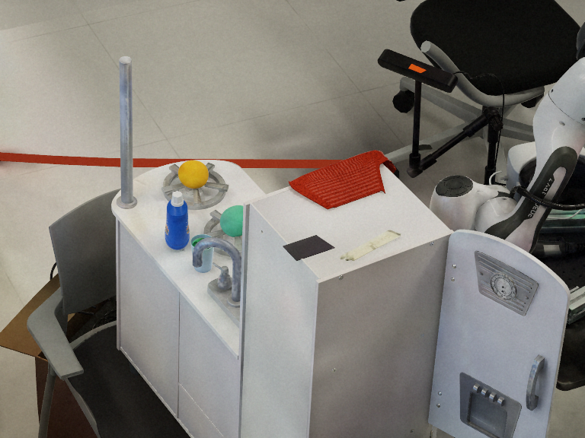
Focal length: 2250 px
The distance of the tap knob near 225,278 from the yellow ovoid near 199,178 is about 1 ft.
